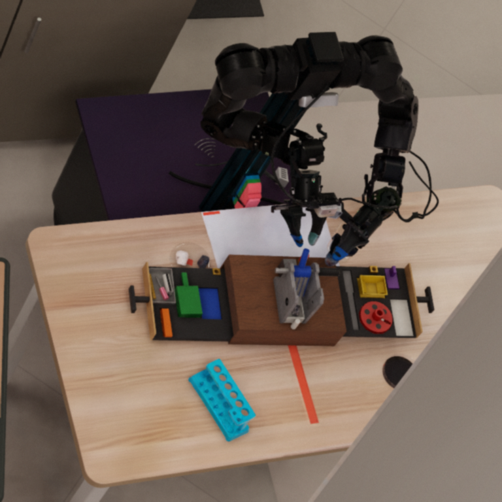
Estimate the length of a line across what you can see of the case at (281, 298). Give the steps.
Physical size ≈ 19.7 cm
Edge pixels: (280, 345), (282, 256)
Apparent size = √((282 - 280)² + (345 - 256)²) = 89 px
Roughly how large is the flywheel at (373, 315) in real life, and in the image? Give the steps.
Physical size ≈ 7.6 cm
Edge pixels: (362, 306), (388, 328)
Apparent size = √((388 - 362)² + (328 - 306)²) = 34 px
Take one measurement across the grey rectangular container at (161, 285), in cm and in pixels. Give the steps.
Physical size ≈ 4.4 cm
Edge pixels: (153, 286), (173, 284)
Apparent size = √((173 - 153)² + (286 - 284)²) = 20 px
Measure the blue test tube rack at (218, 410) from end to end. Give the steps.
Physical size ≈ 16.2 cm
Edge pixels: (204, 370), (245, 434)
Apparent size = √((245 - 204)² + (434 - 370)²) = 76 px
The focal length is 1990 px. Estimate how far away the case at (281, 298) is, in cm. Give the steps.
Distance = focal length · physical size / apparent size = 1990 · 19.7 / 89 = 440.5 cm
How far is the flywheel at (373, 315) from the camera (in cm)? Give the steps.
Distance = focal length · physical size / apparent size = 1990 · 7.6 / 34 = 444.8 cm
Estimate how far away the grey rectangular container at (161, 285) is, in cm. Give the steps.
Distance = focal length · physical size / apparent size = 1990 · 4.4 / 20 = 437.8 cm
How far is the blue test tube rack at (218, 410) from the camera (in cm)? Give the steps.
Distance = focal length · physical size / apparent size = 1990 · 16.2 / 76 = 424.2 cm
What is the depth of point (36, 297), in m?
4.487
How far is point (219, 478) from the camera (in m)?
5.042
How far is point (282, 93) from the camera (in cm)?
427.8
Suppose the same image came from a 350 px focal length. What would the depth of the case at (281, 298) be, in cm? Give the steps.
Distance = focal length · physical size / apparent size = 350 · 19.7 / 89 = 77.5 cm
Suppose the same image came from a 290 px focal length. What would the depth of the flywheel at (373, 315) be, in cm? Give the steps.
Distance = focal length · physical size / apparent size = 290 · 7.6 / 34 = 64.8 cm
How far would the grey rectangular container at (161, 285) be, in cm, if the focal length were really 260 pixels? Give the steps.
Distance = focal length · physical size / apparent size = 260 · 4.4 / 20 = 57.2 cm
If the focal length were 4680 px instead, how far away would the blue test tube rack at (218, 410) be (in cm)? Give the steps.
Distance = focal length · physical size / apparent size = 4680 · 16.2 / 76 = 997.6 cm
